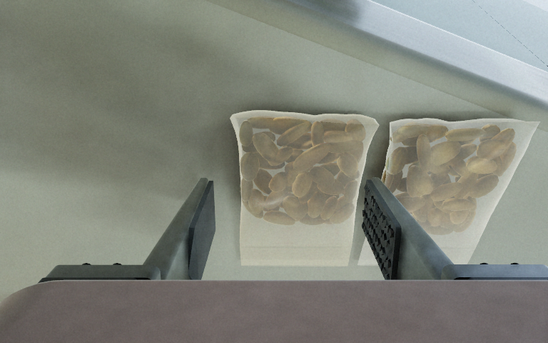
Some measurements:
whats closer to the camera the surface at [509, 321] or the surface at [409, 237]
Return JSON. Answer: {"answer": "surface at [509, 321]"}
What's the distance from my viewpoint to the surface at [143, 271], in cm? Return JSON. Answer: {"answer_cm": 10.8}
Say the depth of the surface at [382, 341]. Measure in cm. Return JSON. Answer: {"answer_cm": 7.5}
What's the spatial distance between the surface at [143, 271] and the surface at [382, 341], in cm? Return JSON. Answer: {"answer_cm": 6.1}
distance camera the surface at [328, 289]
Measure in cm. Return JSON. Answer: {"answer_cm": 9.0}
How far away from the viewer does the surface at [488, 276] sit, in cm? Return JSON. Answer: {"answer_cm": 10.5}
How far is the surface at [378, 241] from me, looking through this camera, in cm? Return JSON. Answer: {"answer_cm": 16.8}
What is the true 3D distance from the surface at [488, 276] to the surface at [409, 237], in cm? Return JSON. Answer: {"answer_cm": 3.5}
